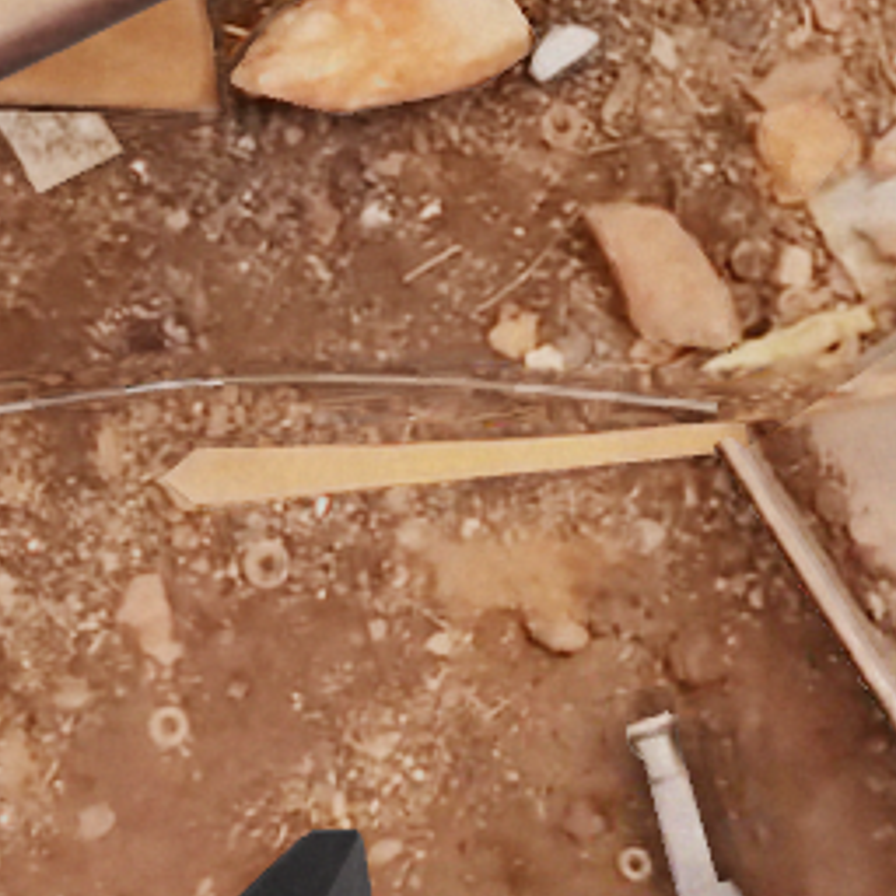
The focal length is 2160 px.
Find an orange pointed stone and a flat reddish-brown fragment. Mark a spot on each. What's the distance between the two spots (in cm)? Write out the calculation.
Orange pointed stone: at (439, 22), depth ≈ 78.3 cm
Flat reddish-brown fragment: at (649, 274), depth ≈ 77.5 cm
Gap across the image ≈ 11.9 cm
Depth gap = 78.3 - 77.5 = 0.8 cm
Straight-line distance = √(gap across the image² + depth gap²) = √(11.9² + 0.8²) = 11.9 cm
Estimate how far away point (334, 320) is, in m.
0.796
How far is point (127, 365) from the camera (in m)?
0.807
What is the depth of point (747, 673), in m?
0.741
